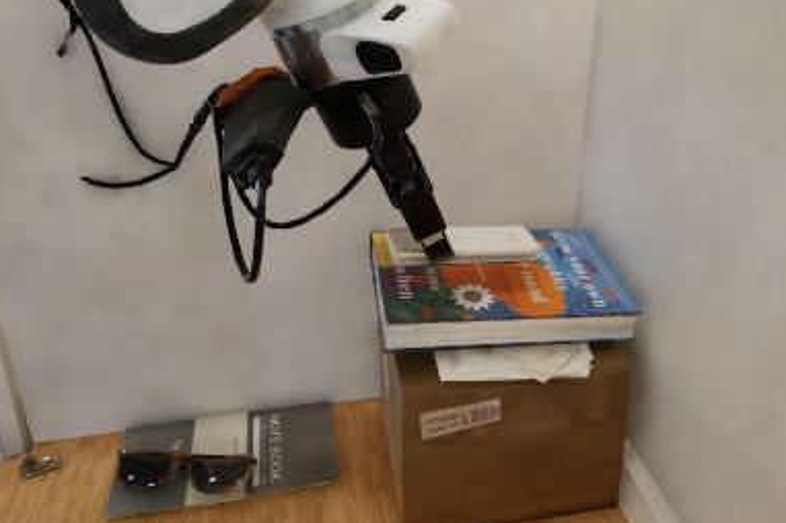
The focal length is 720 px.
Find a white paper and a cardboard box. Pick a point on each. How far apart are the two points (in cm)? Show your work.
White paper: pixel (453, 369), depth ≈ 61.5 cm
Cardboard box: pixel (552, 427), depth ≈ 64.6 cm
Offset in the image plane ≈ 10.3 cm
Depth offset = 64.6 − 61.5 = 3.1 cm
Straight-line distance = √(offset in the image plane² + depth offset²) = √(10.3² + 3.1²) = 10.8 cm
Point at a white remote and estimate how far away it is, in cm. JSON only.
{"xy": [492, 243], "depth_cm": 63.8}
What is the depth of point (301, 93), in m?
0.505
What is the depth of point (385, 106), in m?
0.517
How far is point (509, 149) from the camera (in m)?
0.776
